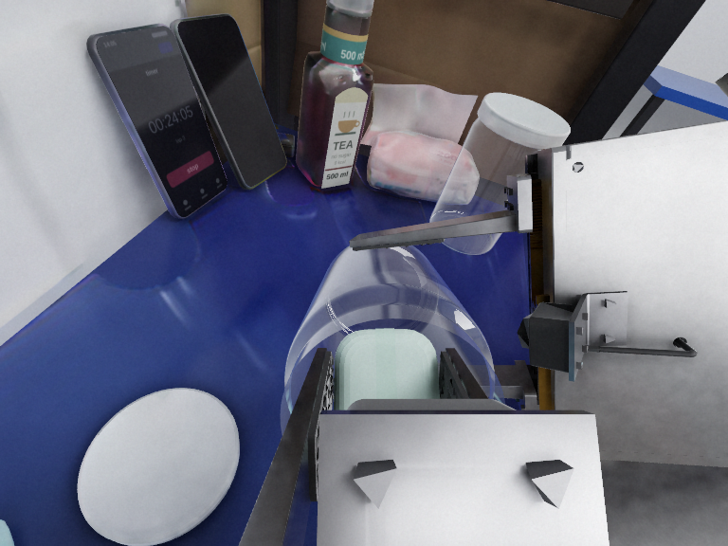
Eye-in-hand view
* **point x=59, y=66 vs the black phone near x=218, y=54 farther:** black phone near x=218, y=54
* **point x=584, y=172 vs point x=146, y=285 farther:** point x=146, y=285
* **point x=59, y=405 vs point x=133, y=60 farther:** point x=133, y=60
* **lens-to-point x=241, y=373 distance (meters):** 0.256
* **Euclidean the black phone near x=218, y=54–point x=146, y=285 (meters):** 0.235
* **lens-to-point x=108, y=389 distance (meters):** 0.229
